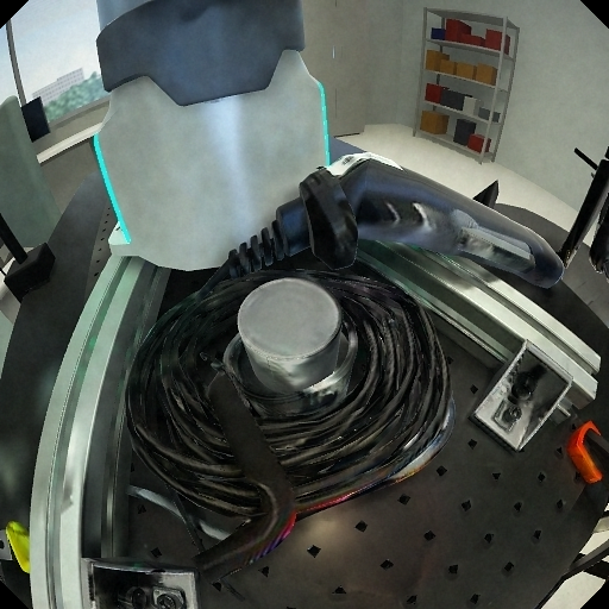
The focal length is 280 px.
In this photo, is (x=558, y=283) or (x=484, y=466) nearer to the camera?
(x=484, y=466)

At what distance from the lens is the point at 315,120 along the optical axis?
0.488 feet

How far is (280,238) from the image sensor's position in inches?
4.90

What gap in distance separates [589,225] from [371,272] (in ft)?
0.940

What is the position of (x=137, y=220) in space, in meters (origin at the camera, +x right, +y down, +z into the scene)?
(-0.097, -0.049, 0.139)

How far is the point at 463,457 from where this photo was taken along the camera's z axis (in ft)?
0.399

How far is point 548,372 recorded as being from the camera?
10.9 centimetres

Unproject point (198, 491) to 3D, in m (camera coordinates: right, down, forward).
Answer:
(-0.041, 0.073, 0.088)

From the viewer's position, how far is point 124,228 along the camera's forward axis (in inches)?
5.92

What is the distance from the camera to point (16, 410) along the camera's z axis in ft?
0.468

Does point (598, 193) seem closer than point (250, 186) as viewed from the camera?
No

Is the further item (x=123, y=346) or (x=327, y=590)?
(x=123, y=346)

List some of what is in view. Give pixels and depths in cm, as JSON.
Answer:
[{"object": "grey cylinder", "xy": [294, 365], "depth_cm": 10.2}, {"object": "bar clamp", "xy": [589, 451], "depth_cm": 9.5}]

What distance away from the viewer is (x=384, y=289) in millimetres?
167

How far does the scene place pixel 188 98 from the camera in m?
0.089

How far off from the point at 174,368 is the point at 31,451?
16.8cm

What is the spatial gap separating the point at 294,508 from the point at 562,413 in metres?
0.167

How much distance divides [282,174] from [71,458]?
0.579ft
